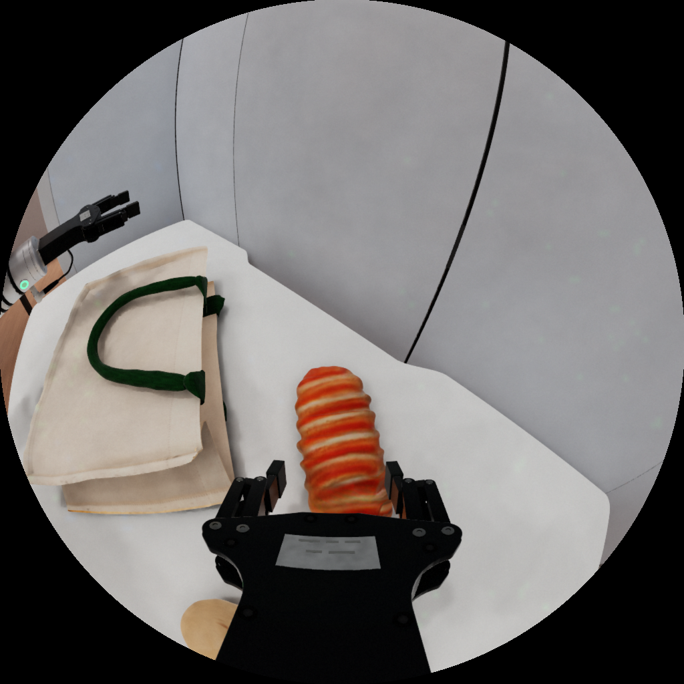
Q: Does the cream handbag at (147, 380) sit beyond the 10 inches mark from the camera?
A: no
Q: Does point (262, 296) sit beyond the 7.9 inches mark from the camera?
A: yes
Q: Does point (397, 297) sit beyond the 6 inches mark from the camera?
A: yes
